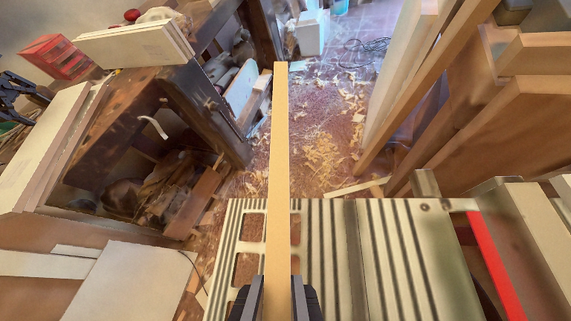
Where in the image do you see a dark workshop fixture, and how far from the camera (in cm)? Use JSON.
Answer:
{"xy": [178, 79], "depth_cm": 65.8}

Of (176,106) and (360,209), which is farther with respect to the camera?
(176,106)

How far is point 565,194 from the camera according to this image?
0.686 ft

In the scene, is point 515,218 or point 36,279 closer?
point 515,218

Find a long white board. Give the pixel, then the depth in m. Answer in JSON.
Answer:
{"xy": [64, 269], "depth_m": 0.722}

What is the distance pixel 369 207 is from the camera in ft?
0.836

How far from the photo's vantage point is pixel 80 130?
54.0 centimetres

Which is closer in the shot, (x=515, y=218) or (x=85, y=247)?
(x=515, y=218)

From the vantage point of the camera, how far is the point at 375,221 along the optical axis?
9.66 inches

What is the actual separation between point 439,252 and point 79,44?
117.2cm

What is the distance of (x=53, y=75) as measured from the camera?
31.36 inches

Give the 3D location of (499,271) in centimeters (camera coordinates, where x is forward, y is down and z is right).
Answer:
(19.6, 12.0, 23.1)

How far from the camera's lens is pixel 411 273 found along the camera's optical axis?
0.211m

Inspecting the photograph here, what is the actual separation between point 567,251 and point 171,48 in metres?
0.877

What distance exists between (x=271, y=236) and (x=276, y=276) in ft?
0.071

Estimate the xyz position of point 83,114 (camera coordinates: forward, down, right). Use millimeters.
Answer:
(561, -141, -623)

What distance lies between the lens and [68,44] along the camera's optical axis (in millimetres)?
754

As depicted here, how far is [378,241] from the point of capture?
23.4 cm

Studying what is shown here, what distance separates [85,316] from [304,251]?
110.6cm
